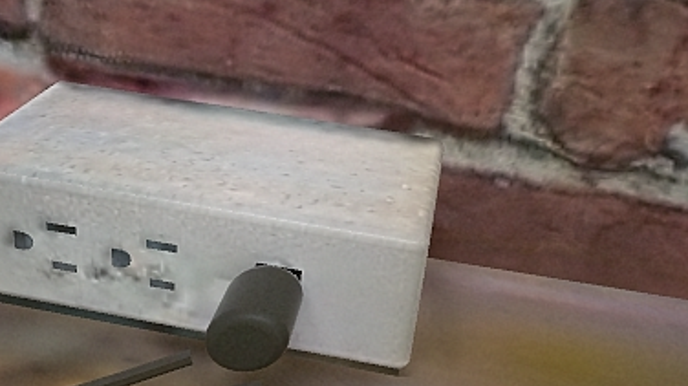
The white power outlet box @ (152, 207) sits twenty-two centimetres from the camera.
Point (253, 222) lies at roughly twenty-two centimetres from the camera.
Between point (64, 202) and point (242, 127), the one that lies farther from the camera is point (242, 127).
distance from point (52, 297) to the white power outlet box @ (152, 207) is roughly five centimetres
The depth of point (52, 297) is twenty-four centimetres.
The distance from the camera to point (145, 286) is twenty-three centimetres.
